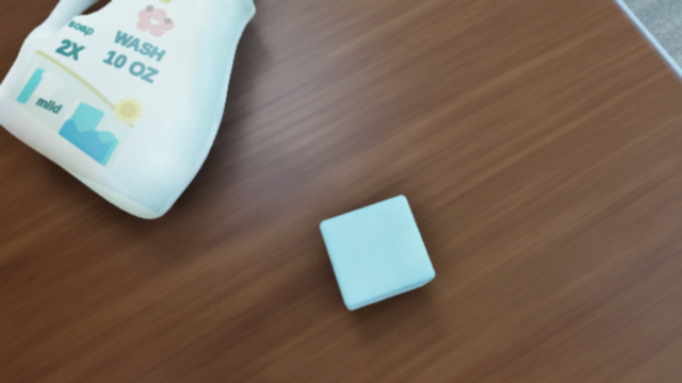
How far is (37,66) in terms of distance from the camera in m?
0.134

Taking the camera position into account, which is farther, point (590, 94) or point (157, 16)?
point (590, 94)

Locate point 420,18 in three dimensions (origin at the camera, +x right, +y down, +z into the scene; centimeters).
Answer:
(2.7, -5.9, 16.9)

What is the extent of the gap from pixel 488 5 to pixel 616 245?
0.291ft

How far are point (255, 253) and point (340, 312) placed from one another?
3.1 centimetres

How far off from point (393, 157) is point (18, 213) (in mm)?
120

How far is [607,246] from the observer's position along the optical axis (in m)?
0.146

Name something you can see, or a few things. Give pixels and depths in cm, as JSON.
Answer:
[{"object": "white detergent bottle", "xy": [115, 106], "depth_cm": 13.0}, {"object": "blue cube", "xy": [379, 267], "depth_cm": 12.4}]

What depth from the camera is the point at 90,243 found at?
0.498 feet

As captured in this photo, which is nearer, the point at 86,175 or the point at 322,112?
the point at 86,175

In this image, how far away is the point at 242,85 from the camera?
6.47 inches

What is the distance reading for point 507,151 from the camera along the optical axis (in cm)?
15.5

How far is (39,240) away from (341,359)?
0.328 feet

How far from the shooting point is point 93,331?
0.475 feet

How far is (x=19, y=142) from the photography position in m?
0.162

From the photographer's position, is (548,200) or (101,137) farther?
(548,200)

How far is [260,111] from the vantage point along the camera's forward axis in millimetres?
162

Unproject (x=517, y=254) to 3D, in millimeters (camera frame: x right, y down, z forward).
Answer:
(52, 19, 146)
